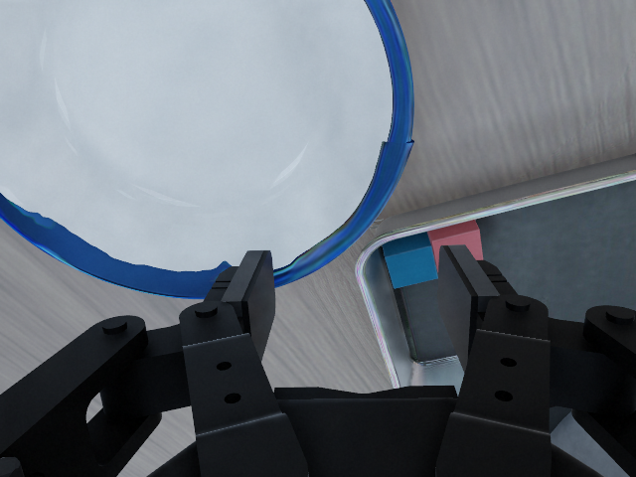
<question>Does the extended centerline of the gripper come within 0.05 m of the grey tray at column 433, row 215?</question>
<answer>Yes.</answer>
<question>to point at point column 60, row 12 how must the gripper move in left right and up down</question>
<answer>The lateral and vertical move bringing the gripper in line with point column 60, row 12 is 0.093 m left and 0.077 m up.</answer>
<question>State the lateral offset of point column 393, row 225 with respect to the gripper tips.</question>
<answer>The off-center distance of point column 393, row 225 from the gripper centerline is 0.018 m right.</answer>
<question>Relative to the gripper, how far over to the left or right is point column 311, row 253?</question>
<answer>The lateral offset of point column 311, row 253 from the gripper fingertips is 0.016 m left.</answer>
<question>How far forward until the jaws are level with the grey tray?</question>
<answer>The fingertips would draw even with the grey tray after a forward move of 0.066 m.</answer>
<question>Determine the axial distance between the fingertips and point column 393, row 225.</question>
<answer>The gripper's remaining advance to be level with point column 393, row 225 is 0.067 m.</answer>
